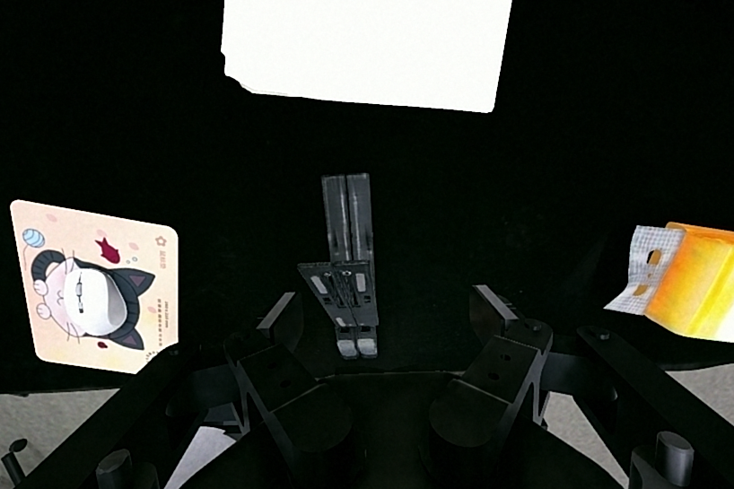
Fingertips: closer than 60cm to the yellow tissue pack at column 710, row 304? yep
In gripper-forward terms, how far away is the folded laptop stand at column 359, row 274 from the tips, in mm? 98mm
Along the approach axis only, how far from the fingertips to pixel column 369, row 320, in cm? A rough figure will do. 23cm
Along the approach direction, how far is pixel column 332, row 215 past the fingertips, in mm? 227mm
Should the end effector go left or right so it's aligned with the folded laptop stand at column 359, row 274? left
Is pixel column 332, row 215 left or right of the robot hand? left
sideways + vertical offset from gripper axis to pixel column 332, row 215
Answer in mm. left by 66mm, up by 15mm
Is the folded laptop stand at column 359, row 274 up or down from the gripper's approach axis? down
